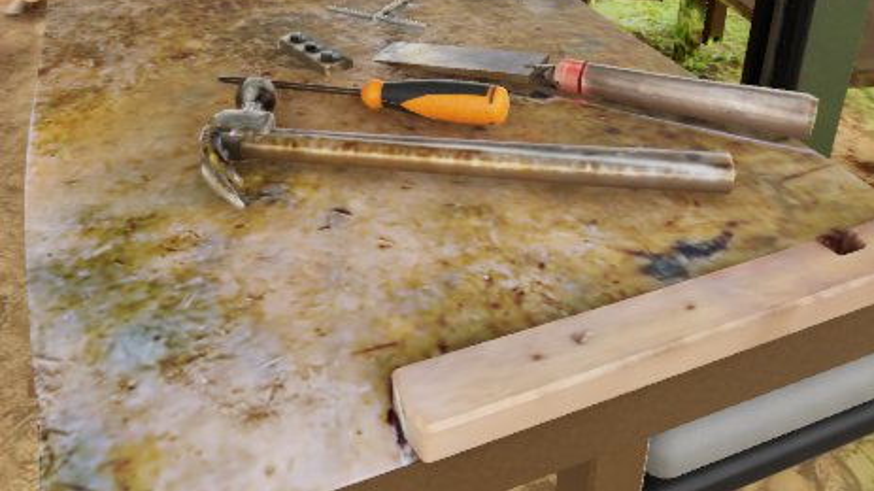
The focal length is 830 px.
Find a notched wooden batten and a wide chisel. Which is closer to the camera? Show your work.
Notched wooden batten: at (516, 378), depth ≈ 35.8 cm
Wide chisel: at (695, 93), depth ≈ 59.5 cm
Comparison: 35.8 < 59.5
Closer to the camera: notched wooden batten
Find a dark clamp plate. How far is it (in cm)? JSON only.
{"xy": [329, 61], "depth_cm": 66.9}
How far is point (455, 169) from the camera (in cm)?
52.7
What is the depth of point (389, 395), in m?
0.377
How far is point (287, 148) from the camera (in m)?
0.536
